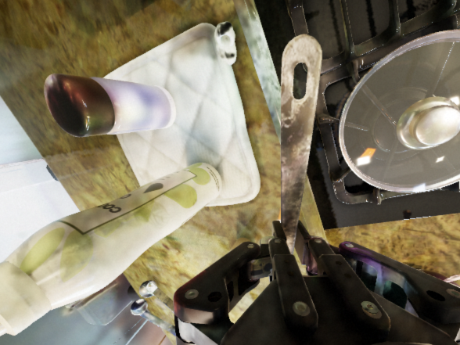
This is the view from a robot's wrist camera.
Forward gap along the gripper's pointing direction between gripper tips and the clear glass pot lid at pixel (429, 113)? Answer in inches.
2.2 inches
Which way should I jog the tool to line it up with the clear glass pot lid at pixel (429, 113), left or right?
right
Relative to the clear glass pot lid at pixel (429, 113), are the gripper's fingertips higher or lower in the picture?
lower
